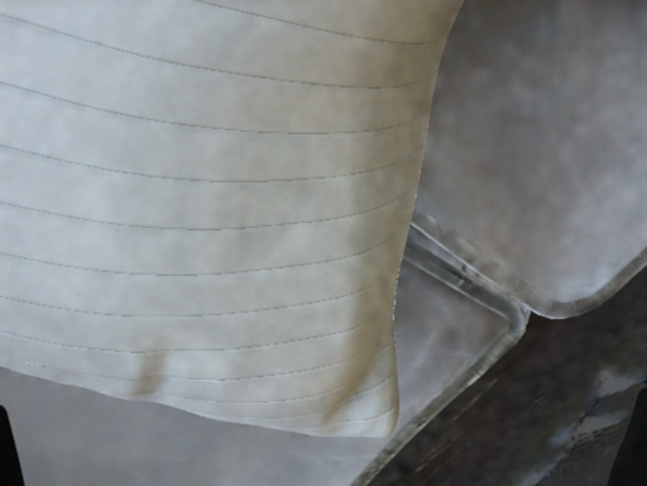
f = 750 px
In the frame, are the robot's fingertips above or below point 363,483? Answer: above
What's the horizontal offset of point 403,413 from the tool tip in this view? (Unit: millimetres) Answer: 42 mm to the right
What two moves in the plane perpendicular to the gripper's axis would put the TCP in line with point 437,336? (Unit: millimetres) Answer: 56 mm to the right, 122 mm down
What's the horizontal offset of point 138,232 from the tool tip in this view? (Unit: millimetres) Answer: 43 mm to the left
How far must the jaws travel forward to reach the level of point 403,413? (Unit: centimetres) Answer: ~21.7 cm
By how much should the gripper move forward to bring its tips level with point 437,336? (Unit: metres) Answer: ~0.215 m
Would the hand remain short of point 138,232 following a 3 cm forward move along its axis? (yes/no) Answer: yes
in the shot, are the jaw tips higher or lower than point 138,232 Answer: lower
